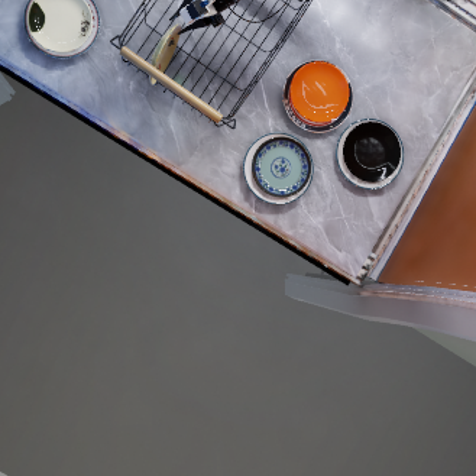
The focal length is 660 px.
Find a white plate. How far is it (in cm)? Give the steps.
Position in the image: (246, 175)
Endpoints: (278, 132), (278, 205)
Apparent size = 205 - 132 = 73 px
Real size: about 18.1 cm
Distance = focal length * real size / apparent size = 660 * 18.1 / 73 = 163.6 cm
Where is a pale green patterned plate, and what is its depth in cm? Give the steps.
Position in the image: (271, 161)
Endpoints: (281, 136), (281, 198)
Apparent size = 198 - 136 = 62 px
Real size: about 15.4 cm
Distance = focal length * real size / apparent size = 660 * 15.4 / 62 = 163.9 cm
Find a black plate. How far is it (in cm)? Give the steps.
Position in the image: (360, 151)
Endpoints: (371, 121), (371, 181)
Apparent size = 181 - 121 = 60 px
Real size: about 15.2 cm
Distance = focal length * real size / apparent size = 660 * 15.2 / 60 = 167.2 cm
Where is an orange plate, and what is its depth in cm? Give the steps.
Position in the image: (327, 94)
Endpoints: (319, 62), (319, 122)
Apparent size = 122 - 62 = 60 px
Real size: about 15.1 cm
Distance = focal length * real size / apparent size = 660 * 15.1 / 60 = 166.1 cm
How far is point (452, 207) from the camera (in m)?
1.555
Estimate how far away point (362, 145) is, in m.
1.679
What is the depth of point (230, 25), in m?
1.648
